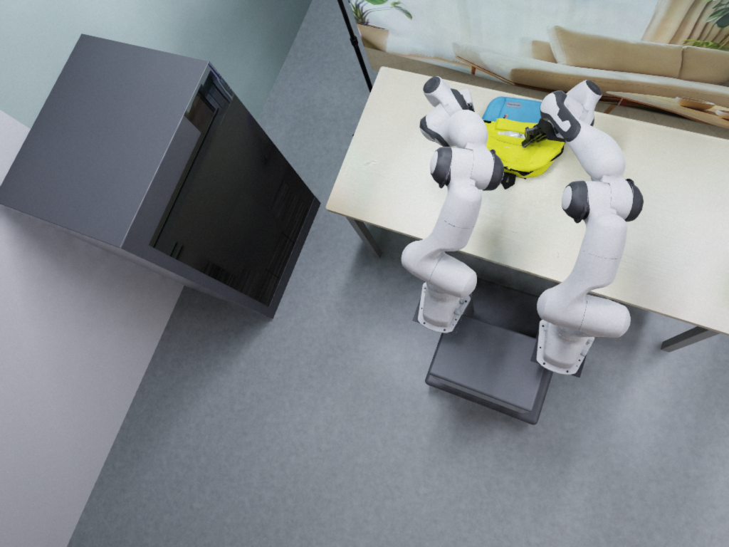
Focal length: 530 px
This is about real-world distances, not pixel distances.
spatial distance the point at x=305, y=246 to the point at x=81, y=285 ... 1.15 m.
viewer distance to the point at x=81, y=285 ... 2.41 m.
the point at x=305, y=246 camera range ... 3.01 m.
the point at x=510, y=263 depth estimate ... 1.97 m.
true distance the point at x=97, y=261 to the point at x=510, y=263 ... 1.85 m.
